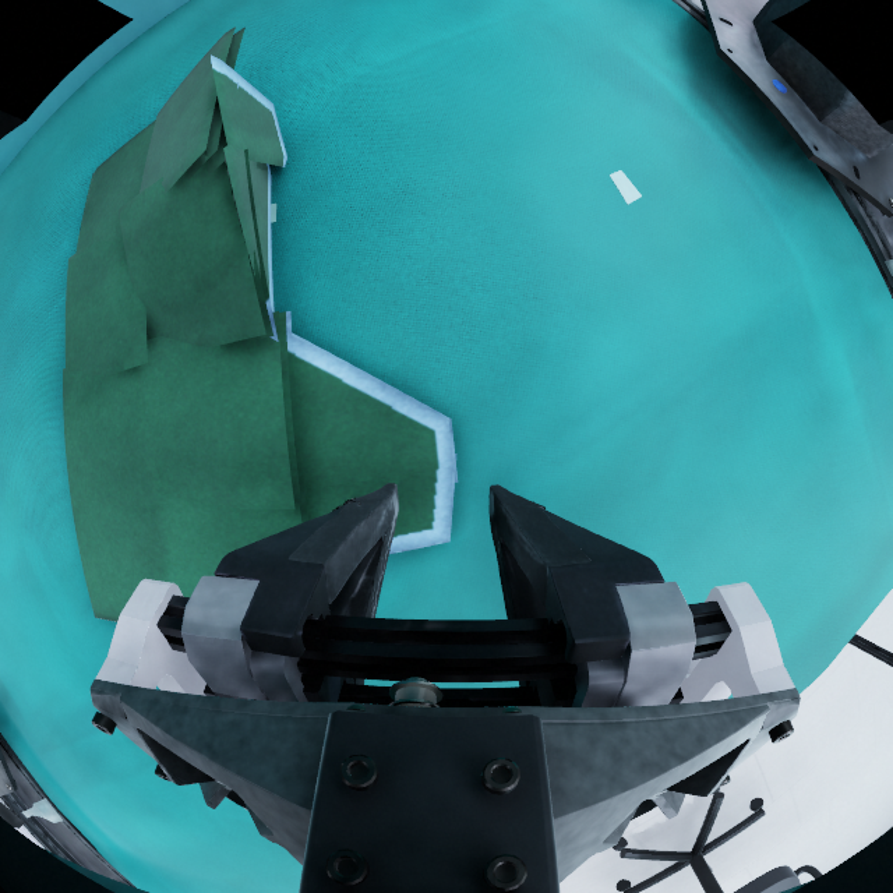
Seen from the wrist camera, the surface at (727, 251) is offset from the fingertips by 15.6 cm to the right.
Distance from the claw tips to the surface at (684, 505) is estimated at 12.5 cm.
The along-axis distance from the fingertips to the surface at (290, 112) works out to 12.8 cm.
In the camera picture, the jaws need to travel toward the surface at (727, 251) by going up.
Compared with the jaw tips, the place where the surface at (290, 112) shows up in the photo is higher.
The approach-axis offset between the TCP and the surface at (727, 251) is 8.9 cm.
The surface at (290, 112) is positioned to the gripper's left.
